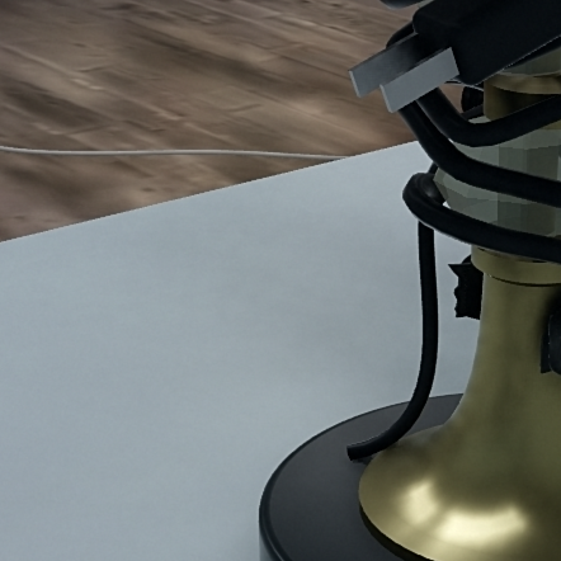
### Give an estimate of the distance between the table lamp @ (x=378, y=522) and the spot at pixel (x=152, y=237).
approximately 27 centimeters

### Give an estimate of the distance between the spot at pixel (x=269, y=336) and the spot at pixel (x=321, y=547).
approximately 17 centimeters

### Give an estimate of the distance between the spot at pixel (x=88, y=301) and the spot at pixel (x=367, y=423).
approximately 16 centimeters

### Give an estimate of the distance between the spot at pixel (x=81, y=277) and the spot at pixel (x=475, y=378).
approximately 24 centimeters

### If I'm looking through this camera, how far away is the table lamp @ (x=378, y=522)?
approximately 45 centimeters

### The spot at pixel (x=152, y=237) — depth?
approximately 70 centimeters

